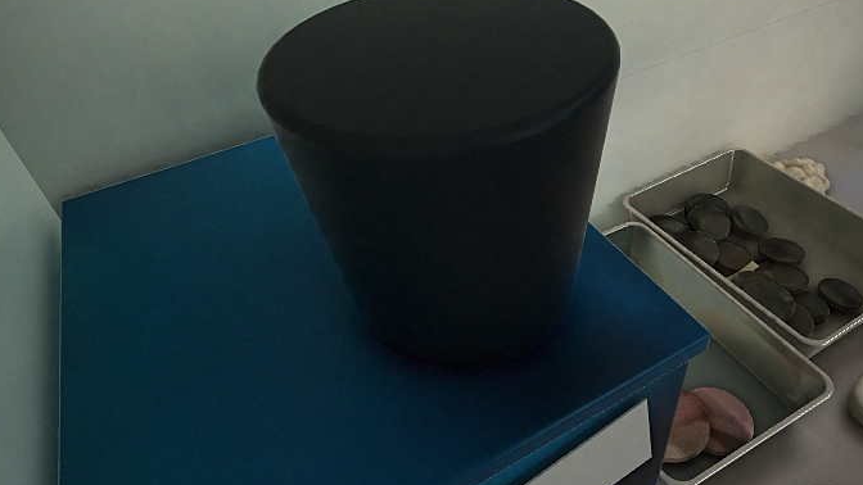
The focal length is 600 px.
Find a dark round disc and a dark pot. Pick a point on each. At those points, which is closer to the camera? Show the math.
Dark round disc: at (749, 222), depth ≈ 71.4 cm
Dark pot: at (410, 150), depth ≈ 17.3 cm
Depths: 17.3 < 71.4
Answer: dark pot
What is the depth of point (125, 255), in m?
0.335
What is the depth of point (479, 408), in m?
0.248
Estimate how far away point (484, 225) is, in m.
0.197
